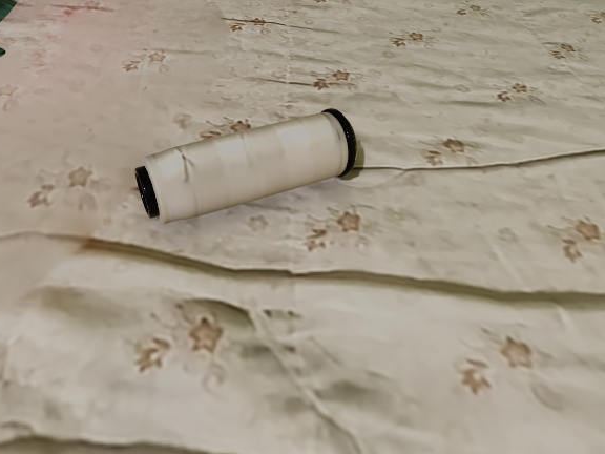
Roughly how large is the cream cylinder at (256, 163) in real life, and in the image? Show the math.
True size ~ 12.2 cm
Opposite edges: (139, 193), (355, 139)
Size in the image = sqrt((355 - 139)**2 + (193 - 139)**2) = 223 px
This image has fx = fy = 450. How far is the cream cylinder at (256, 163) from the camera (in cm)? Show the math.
Distance = focal length * true size / size in the image = 450 * 12.2 / 223 = 24.6 cm
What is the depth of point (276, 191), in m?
0.253
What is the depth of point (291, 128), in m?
0.248
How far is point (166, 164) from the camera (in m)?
0.225
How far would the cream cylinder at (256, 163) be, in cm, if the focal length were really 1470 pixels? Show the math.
Distance = focal length * true size / size in the image = 1470 * 12.2 / 223 = 80.4 cm
